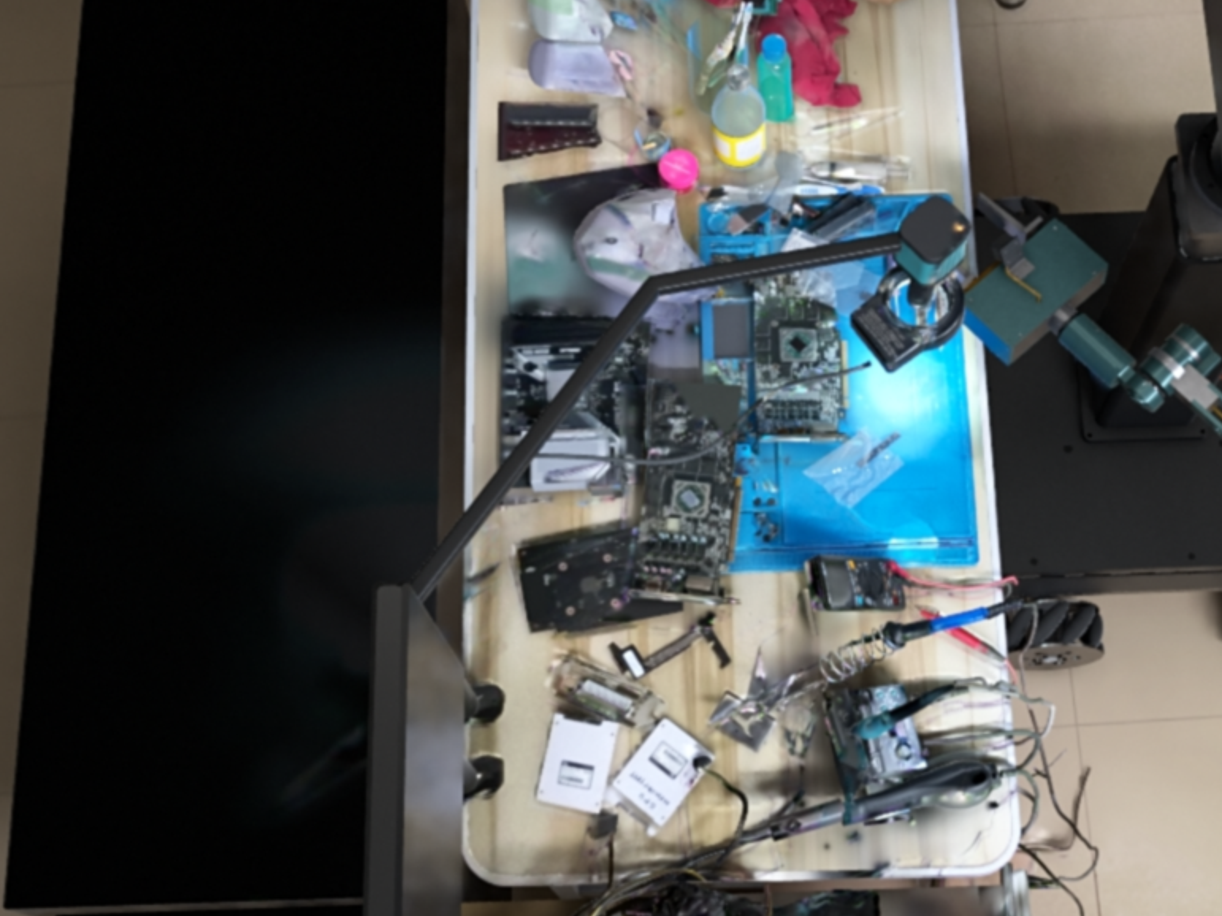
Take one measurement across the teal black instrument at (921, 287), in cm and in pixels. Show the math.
Real size ≈ 9.0 cm
Endpoints: (889, 270), (964, 312)
Size in the image = √((964 − 889)² + (312 − 270)²) = 86 px
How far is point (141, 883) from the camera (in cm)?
200.6
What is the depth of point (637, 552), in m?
2.067
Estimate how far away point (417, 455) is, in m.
2.153
